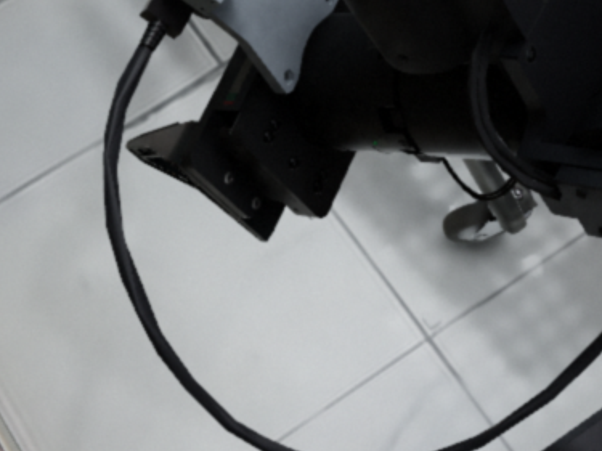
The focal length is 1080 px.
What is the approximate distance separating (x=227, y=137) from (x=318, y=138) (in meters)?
0.04

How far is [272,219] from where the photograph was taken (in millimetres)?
479

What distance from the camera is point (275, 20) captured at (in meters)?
0.42

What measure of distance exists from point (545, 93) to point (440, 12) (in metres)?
0.04

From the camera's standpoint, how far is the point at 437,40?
1.159ft

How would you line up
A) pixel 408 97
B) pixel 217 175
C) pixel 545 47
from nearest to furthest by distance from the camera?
1. pixel 545 47
2. pixel 408 97
3. pixel 217 175

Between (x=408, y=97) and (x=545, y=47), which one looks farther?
(x=408, y=97)

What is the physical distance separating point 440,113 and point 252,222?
11.2cm

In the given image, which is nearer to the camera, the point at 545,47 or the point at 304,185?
the point at 545,47

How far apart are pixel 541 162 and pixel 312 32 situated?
12.5cm

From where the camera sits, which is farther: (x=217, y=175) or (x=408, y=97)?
(x=217, y=175)

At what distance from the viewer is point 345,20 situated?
0.43 metres

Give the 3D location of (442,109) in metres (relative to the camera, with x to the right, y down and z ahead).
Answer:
(0.051, -0.042, 0.391)

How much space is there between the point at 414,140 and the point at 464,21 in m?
0.07

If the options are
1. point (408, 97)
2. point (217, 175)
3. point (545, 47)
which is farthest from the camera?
point (217, 175)

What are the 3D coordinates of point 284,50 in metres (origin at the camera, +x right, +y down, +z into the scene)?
(-0.006, -0.068, 0.422)

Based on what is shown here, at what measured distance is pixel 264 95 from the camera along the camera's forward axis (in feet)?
1.41

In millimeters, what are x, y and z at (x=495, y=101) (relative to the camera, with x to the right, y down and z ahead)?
(67, -43, 376)

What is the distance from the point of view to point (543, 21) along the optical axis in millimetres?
344

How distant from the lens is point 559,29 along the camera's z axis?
351 mm

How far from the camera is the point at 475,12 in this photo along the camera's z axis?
340mm

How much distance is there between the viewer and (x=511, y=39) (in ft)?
1.12

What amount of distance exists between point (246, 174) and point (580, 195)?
15.4cm
